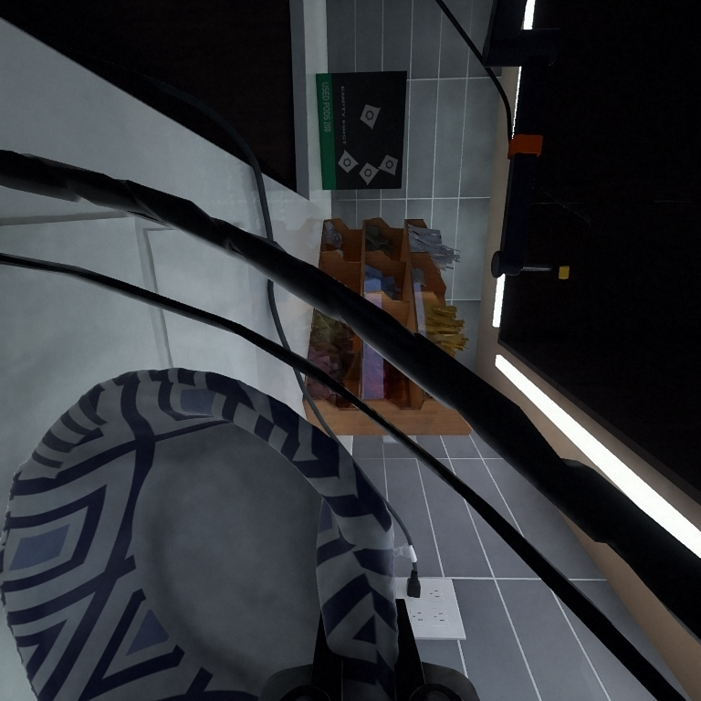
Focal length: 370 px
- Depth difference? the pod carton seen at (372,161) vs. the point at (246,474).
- 994 mm
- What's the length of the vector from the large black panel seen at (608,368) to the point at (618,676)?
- 673 mm
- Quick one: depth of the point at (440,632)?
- 654 mm
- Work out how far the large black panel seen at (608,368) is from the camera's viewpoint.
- 988 mm
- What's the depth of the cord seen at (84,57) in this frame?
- 384 mm
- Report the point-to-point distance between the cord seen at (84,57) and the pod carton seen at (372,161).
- 868 mm
